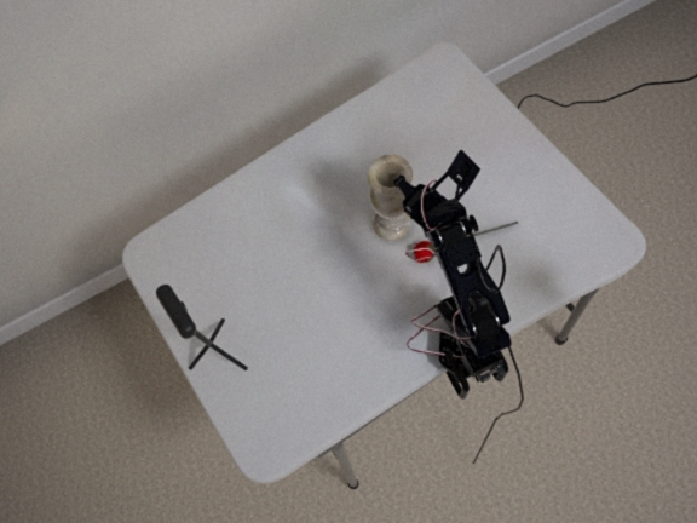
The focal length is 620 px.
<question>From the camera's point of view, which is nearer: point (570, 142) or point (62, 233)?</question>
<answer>point (62, 233)</answer>
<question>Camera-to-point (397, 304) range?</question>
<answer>around 1122 millimetres</answer>
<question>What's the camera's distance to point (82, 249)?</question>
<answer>around 1793 millimetres</answer>
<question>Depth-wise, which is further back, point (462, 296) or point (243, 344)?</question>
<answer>point (243, 344)</answer>
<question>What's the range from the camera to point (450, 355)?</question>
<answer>around 1032 millimetres</answer>
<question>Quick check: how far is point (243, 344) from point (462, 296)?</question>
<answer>around 457 millimetres</answer>
